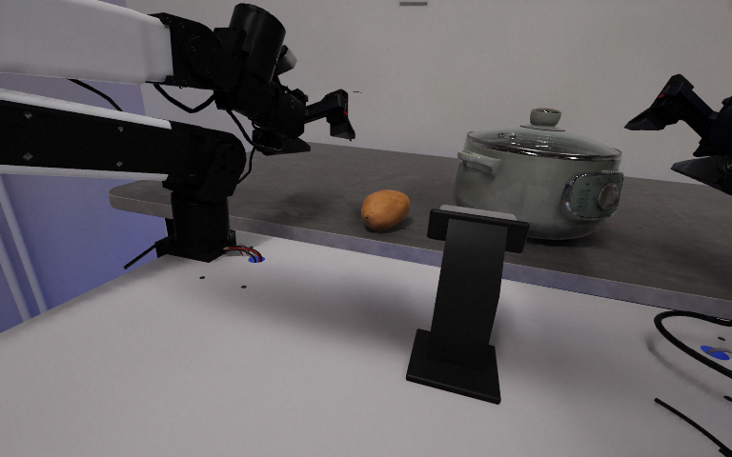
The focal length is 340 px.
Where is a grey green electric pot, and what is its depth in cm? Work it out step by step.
Position in the image: (582, 201)
Edges: (532, 237), (541, 154)
Size in pixels = √((541 - 532)² + (237 - 154)²) = 83 px
True size ≈ 12.6 cm
Depth = focal length · true size / size in pixels = 340 · 12.6 / 83 = 51.6 cm
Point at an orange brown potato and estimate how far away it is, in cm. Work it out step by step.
Position in the image: (392, 212)
Edges: (377, 191), (394, 225)
Size in pixels = √((394 - 377)² + (225 - 191)²) = 38 px
True size ≈ 5.9 cm
Depth = focal length · true size / size in pixels = 340 · 5.9 / 38 = 52.8 cm
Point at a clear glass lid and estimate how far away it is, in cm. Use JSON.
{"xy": [546, 120], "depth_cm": 54.7}
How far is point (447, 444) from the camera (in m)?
0.21
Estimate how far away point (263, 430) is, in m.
0.20
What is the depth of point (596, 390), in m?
0.26
